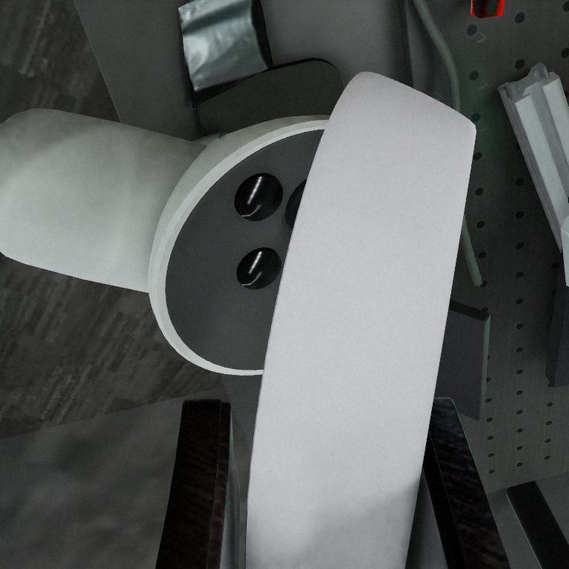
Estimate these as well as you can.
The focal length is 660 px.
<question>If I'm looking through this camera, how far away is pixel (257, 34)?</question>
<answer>33.5cm.</answer>
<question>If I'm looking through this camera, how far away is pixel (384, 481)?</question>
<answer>7.9cm.</answer>
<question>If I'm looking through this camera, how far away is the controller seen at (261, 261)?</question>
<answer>13.8cm.</answer>
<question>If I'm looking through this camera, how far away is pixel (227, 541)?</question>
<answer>7.8cm.</answer>
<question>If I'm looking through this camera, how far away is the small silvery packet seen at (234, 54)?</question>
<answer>33.8cm.</answer>
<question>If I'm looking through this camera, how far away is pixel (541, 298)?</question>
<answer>46.8cm.</answer>
